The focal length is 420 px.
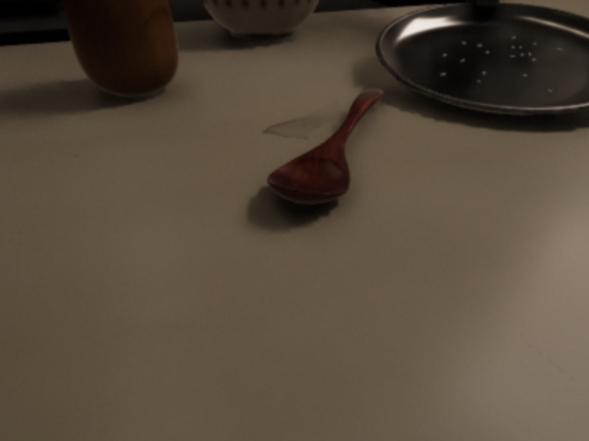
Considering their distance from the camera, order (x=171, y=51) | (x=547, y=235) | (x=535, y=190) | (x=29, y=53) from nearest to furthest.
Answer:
(x=547, y=235), (x=535, y=190), (x=171, y=51), (x=29, y=53)

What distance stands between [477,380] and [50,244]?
17.8 cm

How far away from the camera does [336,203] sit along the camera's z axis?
0.206m

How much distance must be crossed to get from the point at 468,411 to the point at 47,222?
0.192 metres

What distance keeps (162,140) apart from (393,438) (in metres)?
0.216

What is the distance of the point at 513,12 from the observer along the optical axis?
39.3cm

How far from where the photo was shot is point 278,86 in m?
0.341

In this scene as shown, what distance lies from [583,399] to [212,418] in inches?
4.35

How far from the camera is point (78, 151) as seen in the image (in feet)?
0.833

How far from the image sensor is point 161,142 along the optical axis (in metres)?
0.262

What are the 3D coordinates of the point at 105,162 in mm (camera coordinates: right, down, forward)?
(-109, -33, 242)

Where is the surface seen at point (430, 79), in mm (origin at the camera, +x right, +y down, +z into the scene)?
(109, -114, 334)

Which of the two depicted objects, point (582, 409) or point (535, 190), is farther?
point (535, 190)

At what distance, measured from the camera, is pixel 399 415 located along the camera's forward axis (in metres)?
0.120

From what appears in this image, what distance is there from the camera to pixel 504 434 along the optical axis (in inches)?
4.55

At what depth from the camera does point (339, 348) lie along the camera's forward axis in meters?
0.139

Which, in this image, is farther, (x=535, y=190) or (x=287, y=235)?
(x=535, y=190)
